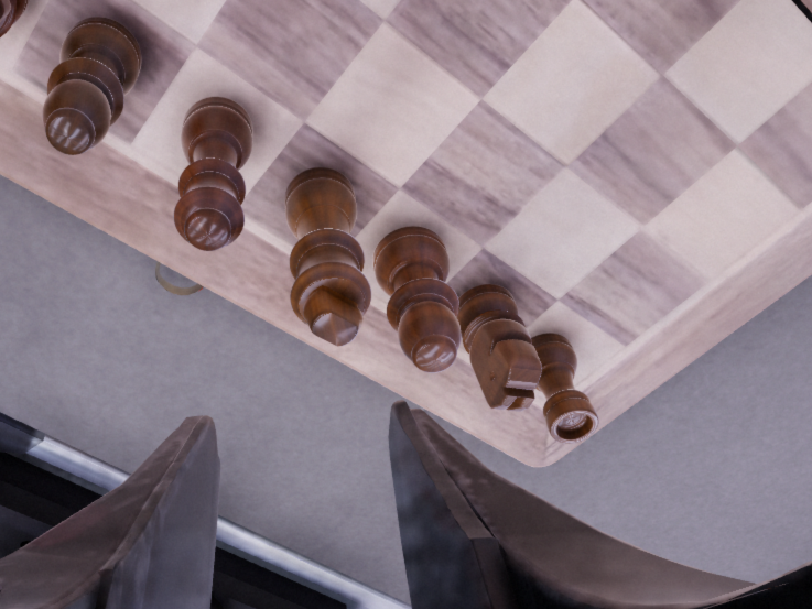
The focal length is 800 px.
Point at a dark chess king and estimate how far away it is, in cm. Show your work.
Pixel: (322, 195)
Opposite edges: (289, 259), (364, 254)
Size in the image = √((364 − 289)² + (259 − 254)²) = 75 px
True size ≈ 1.7 cm
Distance = focal length × true size / size in the image = 800 × 1.7 / 75 = 18.1 cm
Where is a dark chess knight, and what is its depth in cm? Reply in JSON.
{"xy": [511, 379], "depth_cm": 20.1}
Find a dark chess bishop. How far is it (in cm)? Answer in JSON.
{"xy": [85, 55], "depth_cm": 16.8}
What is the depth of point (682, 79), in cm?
19.1
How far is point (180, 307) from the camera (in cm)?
26.0
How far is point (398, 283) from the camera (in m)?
0.207
